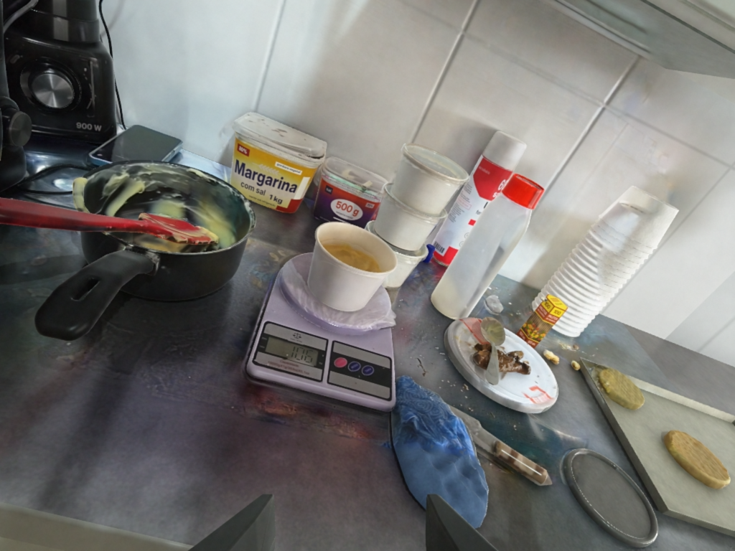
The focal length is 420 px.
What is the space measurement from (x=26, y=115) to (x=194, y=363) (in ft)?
1.108

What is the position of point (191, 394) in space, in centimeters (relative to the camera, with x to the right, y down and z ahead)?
(-15.2, 10.3, 35.9)

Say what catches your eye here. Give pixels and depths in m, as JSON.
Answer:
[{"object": "metal spoon", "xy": [491, 327], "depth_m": 0.621}, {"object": "lilac digital kitchen scale", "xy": [298, 354], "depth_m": 0.424}, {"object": "red spatula", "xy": [57, 217], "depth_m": 0.307}, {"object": "translucent plastic bottle", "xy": [476, 260], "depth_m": 0.589}]

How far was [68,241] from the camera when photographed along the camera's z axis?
450 millimetres

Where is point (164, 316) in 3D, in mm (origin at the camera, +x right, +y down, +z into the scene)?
(-204, 41, 418)

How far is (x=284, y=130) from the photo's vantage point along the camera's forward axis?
697 mm

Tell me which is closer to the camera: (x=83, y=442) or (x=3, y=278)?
(x=83, y=442)

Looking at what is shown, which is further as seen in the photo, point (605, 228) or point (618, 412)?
point (605, 228)

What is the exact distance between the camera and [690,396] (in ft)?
2.476

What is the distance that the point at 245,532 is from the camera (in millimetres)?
80

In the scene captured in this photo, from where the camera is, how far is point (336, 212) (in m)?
0.717

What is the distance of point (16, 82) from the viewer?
0.527 meters

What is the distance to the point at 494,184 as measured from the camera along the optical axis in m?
0.711

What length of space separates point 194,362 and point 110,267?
12.6cm

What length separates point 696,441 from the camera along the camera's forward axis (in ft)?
1.972

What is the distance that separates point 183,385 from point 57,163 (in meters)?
0.408

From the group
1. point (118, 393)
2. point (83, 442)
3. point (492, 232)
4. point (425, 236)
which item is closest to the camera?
point (83, 442)

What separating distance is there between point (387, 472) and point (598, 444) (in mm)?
321
